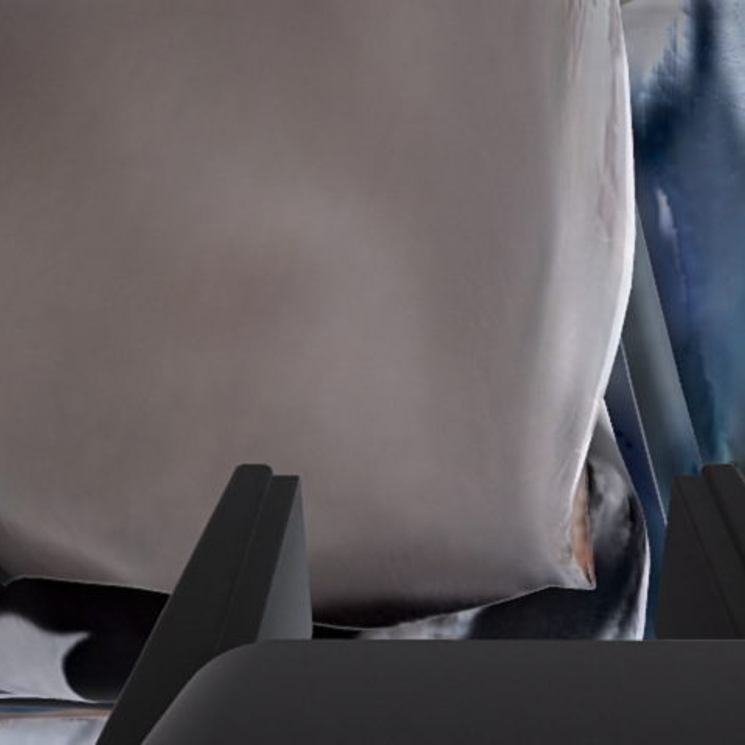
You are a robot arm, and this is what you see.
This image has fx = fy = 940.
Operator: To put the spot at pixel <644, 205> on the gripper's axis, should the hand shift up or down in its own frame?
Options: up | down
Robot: down
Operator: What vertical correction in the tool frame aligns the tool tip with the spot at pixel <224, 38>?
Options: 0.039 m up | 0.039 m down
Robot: 0.039 m up
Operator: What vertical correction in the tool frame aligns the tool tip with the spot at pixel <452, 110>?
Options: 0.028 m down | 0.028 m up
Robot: 0.028 m up
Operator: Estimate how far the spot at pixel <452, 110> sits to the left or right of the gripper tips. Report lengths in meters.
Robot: 0.003 m left.
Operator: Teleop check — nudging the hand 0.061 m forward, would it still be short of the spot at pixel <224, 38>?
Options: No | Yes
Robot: Yes
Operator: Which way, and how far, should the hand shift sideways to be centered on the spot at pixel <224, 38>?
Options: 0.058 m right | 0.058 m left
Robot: 0.058 m left
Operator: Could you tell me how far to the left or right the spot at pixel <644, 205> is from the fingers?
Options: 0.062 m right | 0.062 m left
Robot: 0.062 m right
